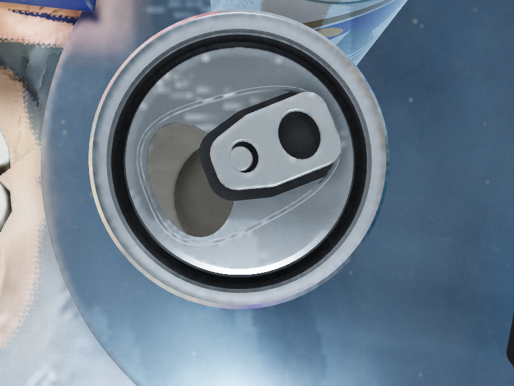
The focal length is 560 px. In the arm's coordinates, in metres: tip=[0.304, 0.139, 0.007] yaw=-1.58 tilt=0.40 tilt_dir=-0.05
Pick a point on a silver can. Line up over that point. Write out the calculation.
Silver can: at (212, 210)
Spot straight below the gripper: (245, 270)
Offset right in the picture ~ -0.010 m
Offset up in the picture ~ 0.014 m
Picture right, in the arm's axes = (cos(yaw), sin(yaw)) = (cos(-1.58), sin(-1.58)) = (-0.009, -1.000)
Picture up, in the arm's axes = (-sin(yaw), cos(yaw)) = (1.000, -0.009)
Move = offset right * picture right + offset up * picture up = -0.010 * (-0.009, -1.000) + 0.014 * (1.000, -0.009) = (0.014, 0.010) m
Goal = tip + move = (0.304, 0.139) + (0.014, 0.010) = (0.318, 0.149) m
Distance to move = sqrt(0.014**2 + 0.010**2) = 0.017 m
Lined up to begin with (within 0.02 m)? 0.017 < 0.02, so yes
